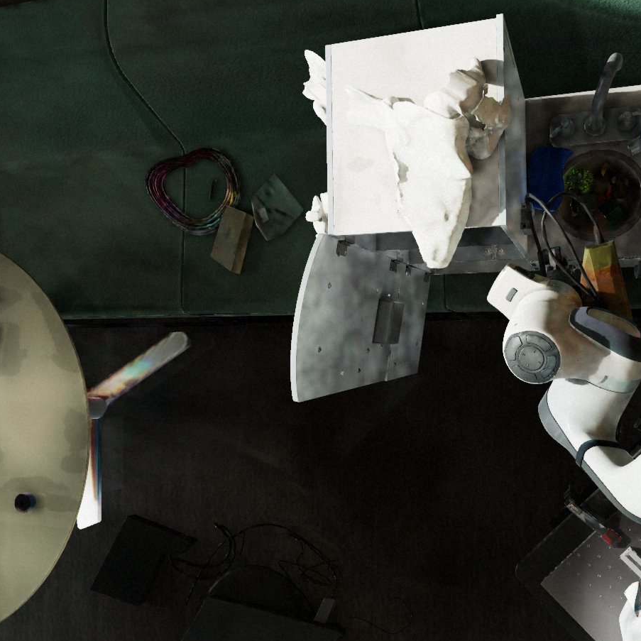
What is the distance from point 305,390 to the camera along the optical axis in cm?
105.0

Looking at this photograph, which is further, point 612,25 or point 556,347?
point 612,25

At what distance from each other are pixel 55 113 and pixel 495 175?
145.6cm

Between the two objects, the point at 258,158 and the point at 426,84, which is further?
the point at 258,158

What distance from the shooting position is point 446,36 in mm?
969

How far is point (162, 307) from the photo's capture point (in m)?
2.041

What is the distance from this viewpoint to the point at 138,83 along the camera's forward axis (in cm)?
179.4

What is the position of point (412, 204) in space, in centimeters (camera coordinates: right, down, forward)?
(12.6, -15.8, 95.4)

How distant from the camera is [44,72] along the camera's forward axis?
1815mm

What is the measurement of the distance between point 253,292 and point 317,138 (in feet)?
1.488

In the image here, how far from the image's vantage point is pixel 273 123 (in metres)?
1.883

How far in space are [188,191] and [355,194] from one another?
1.123m

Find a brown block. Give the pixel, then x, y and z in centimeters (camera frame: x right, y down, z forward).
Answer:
[232,254], at (-23.9, -18.0, 190.6)

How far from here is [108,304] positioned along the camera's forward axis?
209.8 cm

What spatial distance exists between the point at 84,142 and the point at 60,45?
0.354 metres

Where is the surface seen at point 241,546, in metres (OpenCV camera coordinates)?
(-0.263, 0.756, 2.320)

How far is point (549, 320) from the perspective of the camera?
85.7 centimetres
